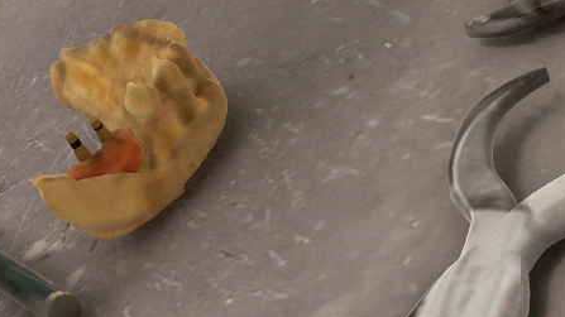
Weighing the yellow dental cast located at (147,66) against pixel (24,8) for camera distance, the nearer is the yellow dental cast located at (147,66).
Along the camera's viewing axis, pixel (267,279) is twenty-eight centimetres out.
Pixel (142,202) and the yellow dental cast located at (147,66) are four centimetres apart.
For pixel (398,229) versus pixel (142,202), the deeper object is pixel (142,202).
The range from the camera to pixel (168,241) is thirty-one centimetres.
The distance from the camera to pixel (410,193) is twenty-eight centimetres.
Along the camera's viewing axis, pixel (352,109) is thirty-one centimetres out.
